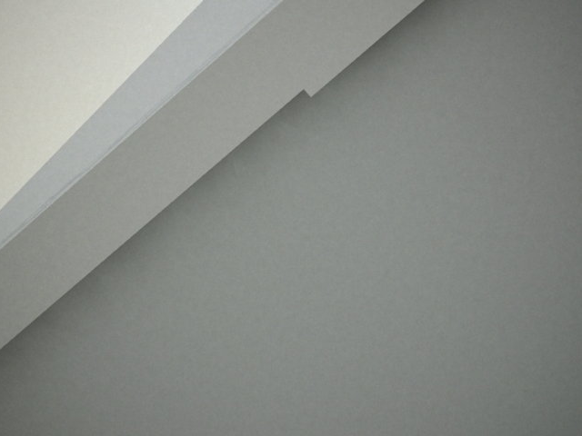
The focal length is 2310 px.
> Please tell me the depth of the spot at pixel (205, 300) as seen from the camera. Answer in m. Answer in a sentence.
That's 3.34 metres.
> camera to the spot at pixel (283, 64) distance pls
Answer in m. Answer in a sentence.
That's 3.16 metres.
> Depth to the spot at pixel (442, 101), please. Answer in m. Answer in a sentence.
The camera is 3.16 metres from the spot at pixel (442, 101).
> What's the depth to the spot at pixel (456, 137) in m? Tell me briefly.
3.17 metres or so.
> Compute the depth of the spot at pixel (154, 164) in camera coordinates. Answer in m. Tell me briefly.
Maybe 3.25 metres.
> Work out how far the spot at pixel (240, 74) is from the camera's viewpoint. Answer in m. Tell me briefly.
Roughly 3.17 metres from the viewpoint.
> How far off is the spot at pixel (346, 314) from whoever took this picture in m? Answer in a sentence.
I'd estimate 3.30 metres.
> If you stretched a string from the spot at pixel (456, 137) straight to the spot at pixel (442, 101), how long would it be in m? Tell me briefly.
~0.05 metres
